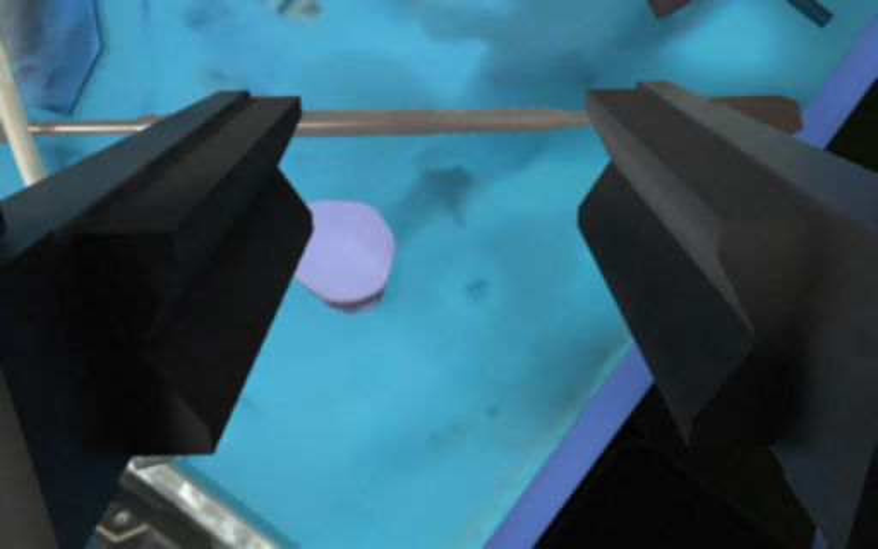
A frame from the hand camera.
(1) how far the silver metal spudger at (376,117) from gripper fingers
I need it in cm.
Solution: 2.6 cm
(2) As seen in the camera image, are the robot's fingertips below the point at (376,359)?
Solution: no
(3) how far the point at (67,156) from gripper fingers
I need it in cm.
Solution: 7.3 cm
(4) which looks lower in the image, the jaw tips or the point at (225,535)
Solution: the point at (225,535)
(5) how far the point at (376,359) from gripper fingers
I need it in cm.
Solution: 4.3 cm
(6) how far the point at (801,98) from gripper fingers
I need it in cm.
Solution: 7.7 cm
